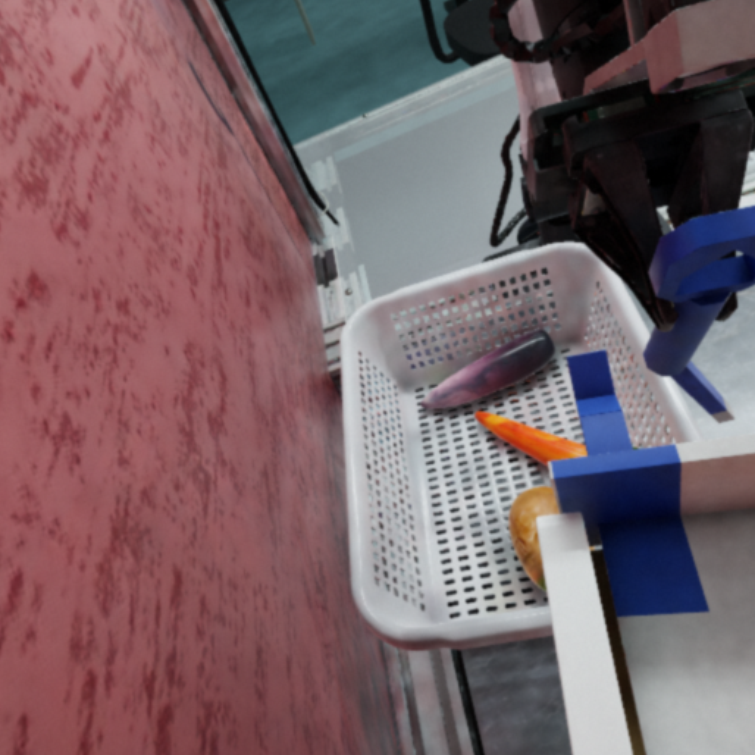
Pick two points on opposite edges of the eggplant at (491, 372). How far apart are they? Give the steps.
Real size ≈ 14.5 cm
Endpoints: (423, 406), (552, 342)
Apparent size = √((552 - 423)² + (406 - 342)²) = 144 px
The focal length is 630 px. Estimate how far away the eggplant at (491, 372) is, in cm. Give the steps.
Distance = focal length · real size / apparent size = 630 · 14.5 / 144 = 63.4 cm
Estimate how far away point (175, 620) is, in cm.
28.0
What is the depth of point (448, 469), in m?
0.613
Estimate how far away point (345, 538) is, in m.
0.588
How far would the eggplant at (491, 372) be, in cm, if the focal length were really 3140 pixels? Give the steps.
Distance = focal length · real size / apparent size = 3140 · 14.5 / 144 = 316.2 cm
